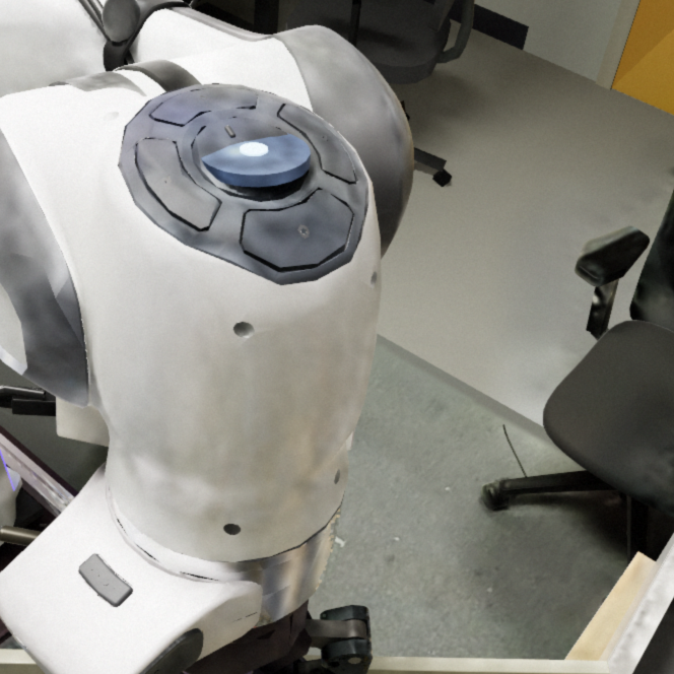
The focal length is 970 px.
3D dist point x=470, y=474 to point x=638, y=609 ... 171.2 centimeters
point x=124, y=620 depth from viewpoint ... 32.3 centimeters
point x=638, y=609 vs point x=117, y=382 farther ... point x=638, y=609
